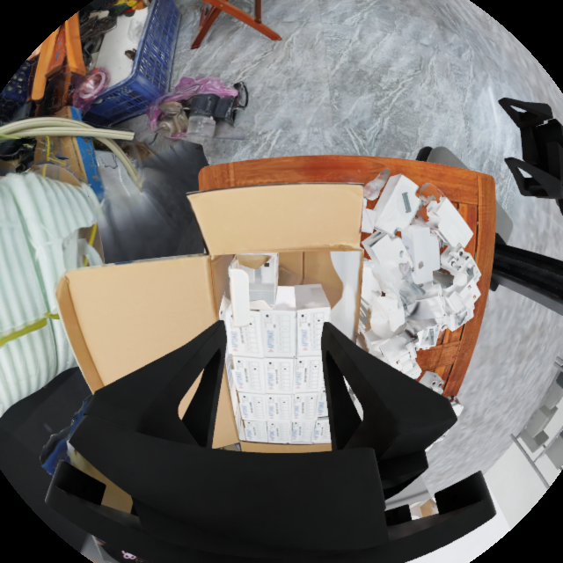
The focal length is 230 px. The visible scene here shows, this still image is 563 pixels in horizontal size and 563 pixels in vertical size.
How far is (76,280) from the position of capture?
0.538 ft

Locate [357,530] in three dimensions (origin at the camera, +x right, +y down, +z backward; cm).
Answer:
(1.3, 4.2, -2.1)

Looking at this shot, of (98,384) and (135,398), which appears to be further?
(98,384)

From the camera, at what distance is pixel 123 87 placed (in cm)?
43.6

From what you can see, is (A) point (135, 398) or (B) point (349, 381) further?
(B) point (349, 381)

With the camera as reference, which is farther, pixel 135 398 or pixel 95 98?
pixel 95 98

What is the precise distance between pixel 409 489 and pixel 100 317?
1.457 ft

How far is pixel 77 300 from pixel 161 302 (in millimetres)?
93

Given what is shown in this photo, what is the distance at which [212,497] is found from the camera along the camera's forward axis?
0.029m

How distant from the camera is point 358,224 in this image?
18.9cm

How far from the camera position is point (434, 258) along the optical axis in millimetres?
251

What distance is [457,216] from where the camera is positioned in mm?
235

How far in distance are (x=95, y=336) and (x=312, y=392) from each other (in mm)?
253

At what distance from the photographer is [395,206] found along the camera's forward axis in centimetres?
23.6

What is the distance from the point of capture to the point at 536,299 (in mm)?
351

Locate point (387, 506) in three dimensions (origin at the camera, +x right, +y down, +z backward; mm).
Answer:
(143, 304, -186)

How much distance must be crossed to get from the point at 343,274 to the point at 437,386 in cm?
27.6
